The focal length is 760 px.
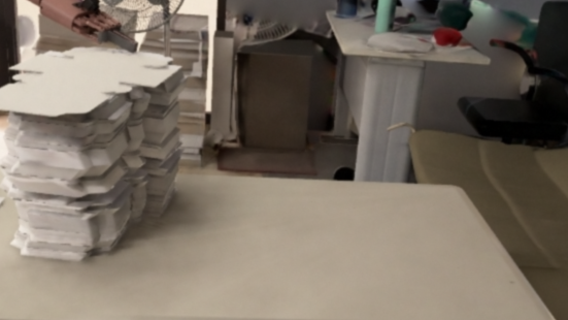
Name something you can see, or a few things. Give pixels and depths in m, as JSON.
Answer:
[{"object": "white cardboard blank", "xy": [60, 88], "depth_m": 1.231}]

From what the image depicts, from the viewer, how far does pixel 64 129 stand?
1172 mm

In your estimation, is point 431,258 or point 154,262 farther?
point 431,258

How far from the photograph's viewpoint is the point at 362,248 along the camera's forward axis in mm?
1388

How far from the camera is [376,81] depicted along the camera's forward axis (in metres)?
3.148

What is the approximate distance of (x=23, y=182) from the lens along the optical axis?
121.9 centimetres

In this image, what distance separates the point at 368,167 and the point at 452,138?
0.513 m

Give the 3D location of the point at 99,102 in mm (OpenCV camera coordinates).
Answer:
(-283, -87, 1176)

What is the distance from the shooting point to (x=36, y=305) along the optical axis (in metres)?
1.130

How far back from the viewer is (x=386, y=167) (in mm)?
3279

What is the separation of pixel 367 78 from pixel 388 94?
109 millimetres

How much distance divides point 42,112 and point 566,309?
1.352 m

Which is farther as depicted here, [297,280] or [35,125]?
[297,280]

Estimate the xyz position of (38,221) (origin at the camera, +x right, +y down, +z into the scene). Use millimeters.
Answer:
(-405, 102, 1256)

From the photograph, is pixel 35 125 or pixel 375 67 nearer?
pixel 35 125

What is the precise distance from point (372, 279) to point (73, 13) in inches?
30.52

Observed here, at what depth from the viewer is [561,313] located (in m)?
1.827

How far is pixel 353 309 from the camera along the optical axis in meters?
1.181
